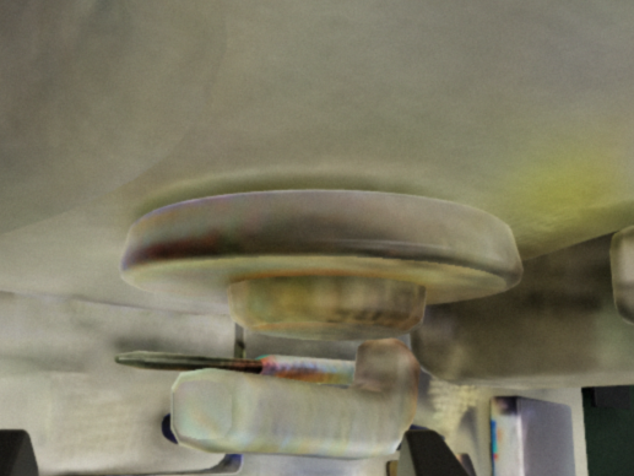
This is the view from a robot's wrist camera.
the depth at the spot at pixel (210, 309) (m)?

0.244m

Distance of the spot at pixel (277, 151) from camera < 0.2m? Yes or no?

yes

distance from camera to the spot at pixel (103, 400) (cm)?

22.3cm

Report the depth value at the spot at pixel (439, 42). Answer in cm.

9.0cm

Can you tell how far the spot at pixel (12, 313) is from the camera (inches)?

8.1in

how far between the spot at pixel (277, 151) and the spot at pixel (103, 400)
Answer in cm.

13.5cm

